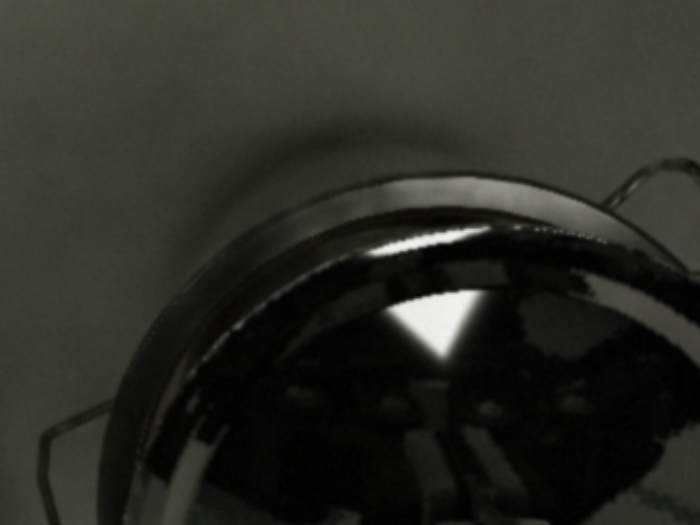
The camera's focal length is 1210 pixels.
Q1. What's the camera depth reading for the spot at pixel [48, 239]?
(A) 10.2 inches (B) 6.5 inches (C) 16.1 inches (D) 25.4 inches
A1. A

Q2. How far apart, point to point, are the spot at pixel [48, 239] and the spot at pixel [44, 447]?
(A) 2.5 inches (B) 1.4 inches
A2. A

Q3. Find the distance between the spot at pixel [225, 213] and the camera.
(A) 5.4 inches (B) 2.9 inches (C) 1.6 inches (D) 9.9 inches
A3. D

